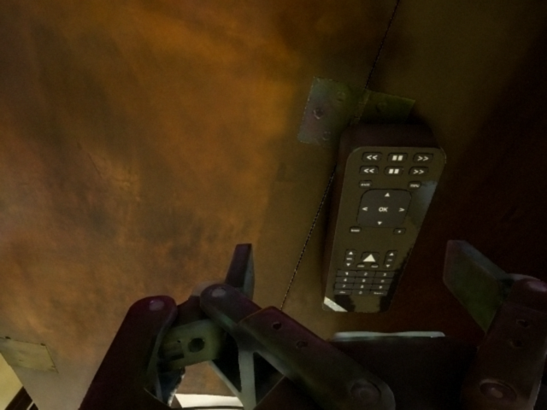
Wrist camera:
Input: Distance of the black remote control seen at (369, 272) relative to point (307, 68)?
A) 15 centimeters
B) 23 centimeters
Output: A
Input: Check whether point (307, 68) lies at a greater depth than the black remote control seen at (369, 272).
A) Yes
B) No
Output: B
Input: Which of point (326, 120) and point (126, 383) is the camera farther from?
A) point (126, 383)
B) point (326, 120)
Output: B
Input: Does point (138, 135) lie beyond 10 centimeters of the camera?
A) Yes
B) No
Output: A
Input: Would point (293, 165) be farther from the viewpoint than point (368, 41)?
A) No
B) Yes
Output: B
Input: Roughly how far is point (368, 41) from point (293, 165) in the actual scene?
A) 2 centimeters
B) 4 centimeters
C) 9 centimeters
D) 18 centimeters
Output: C
